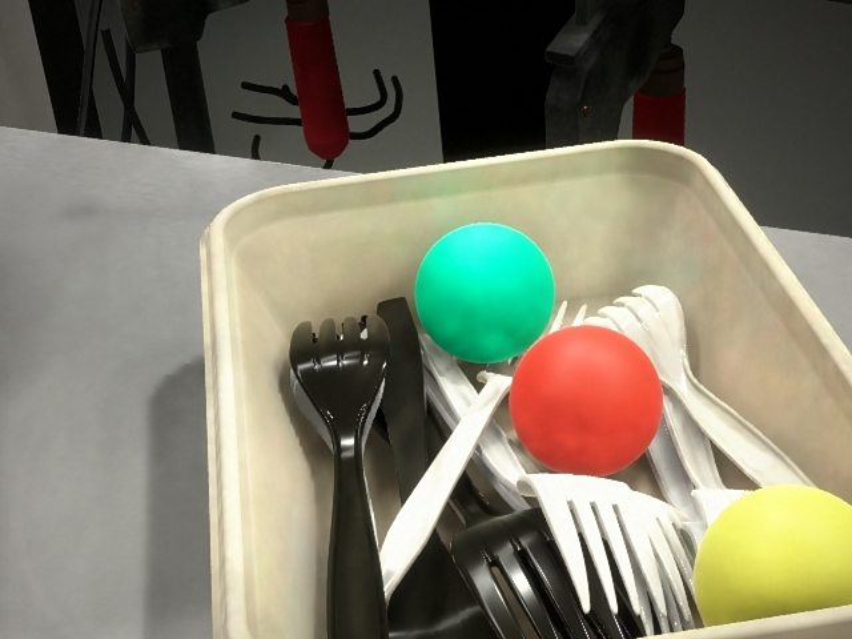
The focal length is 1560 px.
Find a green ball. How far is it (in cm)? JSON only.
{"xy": [471, 280], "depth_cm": 42.7}
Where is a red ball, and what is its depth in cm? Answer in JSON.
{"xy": [577, 393], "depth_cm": 38.6}
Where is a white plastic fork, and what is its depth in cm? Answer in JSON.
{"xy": [630, 517], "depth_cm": 35.1}
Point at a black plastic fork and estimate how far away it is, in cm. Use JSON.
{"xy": [340, 370], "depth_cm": 41.4}
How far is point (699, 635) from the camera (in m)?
0.287
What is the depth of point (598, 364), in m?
0.388
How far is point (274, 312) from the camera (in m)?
0.459
